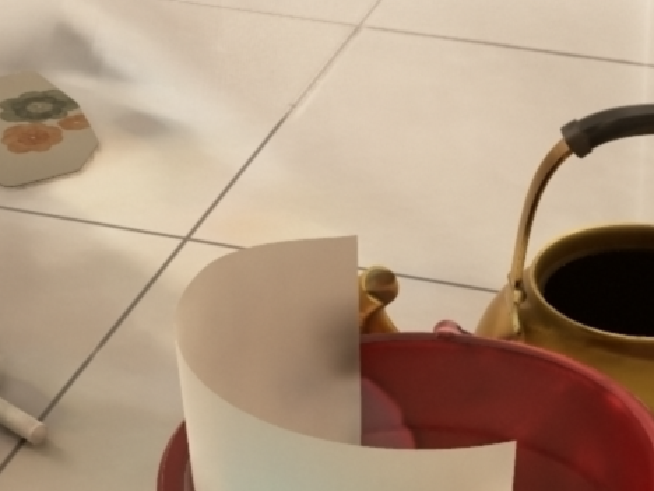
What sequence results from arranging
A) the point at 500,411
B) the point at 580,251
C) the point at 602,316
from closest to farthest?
the point at 500,411
the point at 580,251
the point at 602,316

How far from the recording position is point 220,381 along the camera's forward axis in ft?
3.149

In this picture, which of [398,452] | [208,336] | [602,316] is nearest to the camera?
[398,452]

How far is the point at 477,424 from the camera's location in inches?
40.93

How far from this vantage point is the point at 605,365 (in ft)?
3.520

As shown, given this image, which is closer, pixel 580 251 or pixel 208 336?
pixel 208 336

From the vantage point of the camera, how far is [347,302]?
96.9 cm

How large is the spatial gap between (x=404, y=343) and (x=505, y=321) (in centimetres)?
11.6

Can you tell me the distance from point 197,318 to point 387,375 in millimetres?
144

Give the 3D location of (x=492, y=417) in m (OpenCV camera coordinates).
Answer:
(0.086, 0.090, 1.035)

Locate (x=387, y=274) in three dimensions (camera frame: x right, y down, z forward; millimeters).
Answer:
(34, 16, 1102)

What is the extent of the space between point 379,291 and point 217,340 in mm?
168

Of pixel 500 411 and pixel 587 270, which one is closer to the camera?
pixel 500 411

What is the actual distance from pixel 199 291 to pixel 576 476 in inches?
8.92

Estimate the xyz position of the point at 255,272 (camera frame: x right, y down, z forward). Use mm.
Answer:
(-34, 13, 951)

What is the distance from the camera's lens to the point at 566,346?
1086mm

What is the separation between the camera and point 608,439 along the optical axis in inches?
38.84

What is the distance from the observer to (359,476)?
811 mm

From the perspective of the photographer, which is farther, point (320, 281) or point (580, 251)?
point (580, 251)

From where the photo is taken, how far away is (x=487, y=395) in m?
1.031

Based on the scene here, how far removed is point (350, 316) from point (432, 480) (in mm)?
178

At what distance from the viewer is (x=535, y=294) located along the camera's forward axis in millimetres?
1107

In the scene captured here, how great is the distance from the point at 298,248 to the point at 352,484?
0.170 meters
